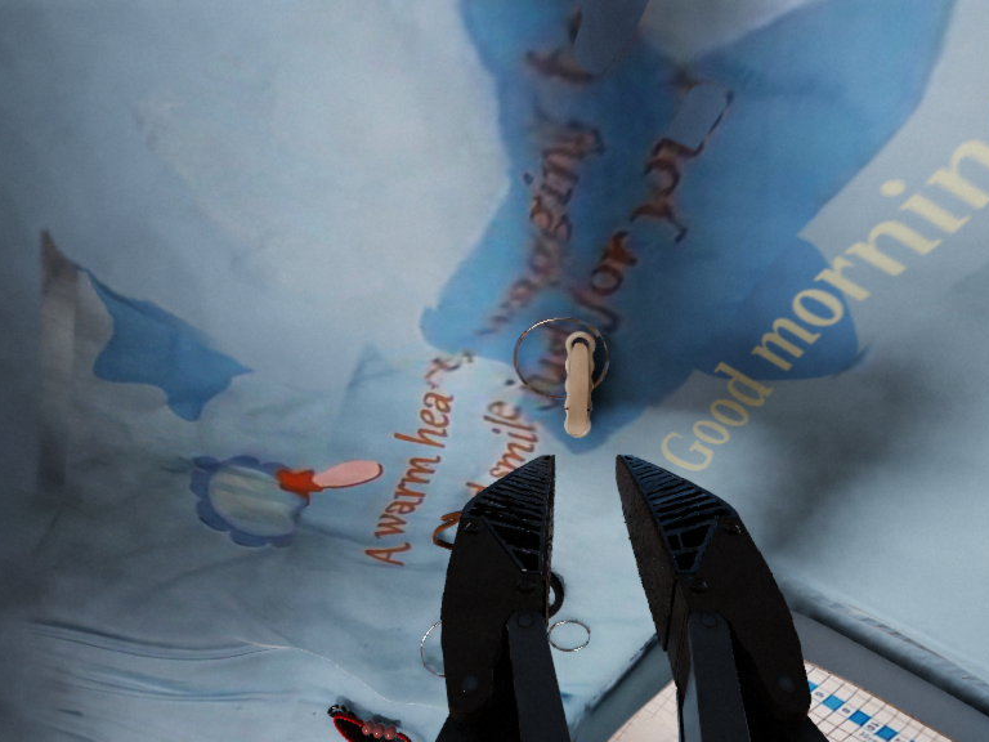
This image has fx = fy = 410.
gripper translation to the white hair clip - Left by 0 centimeters, up by 3 centimeters, forward by 4 centimeters.
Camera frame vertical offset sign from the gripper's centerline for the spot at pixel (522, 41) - Up.
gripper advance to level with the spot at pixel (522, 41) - 2 centimeters.
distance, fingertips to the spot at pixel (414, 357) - 10 centimeters.
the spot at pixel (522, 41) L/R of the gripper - Left.
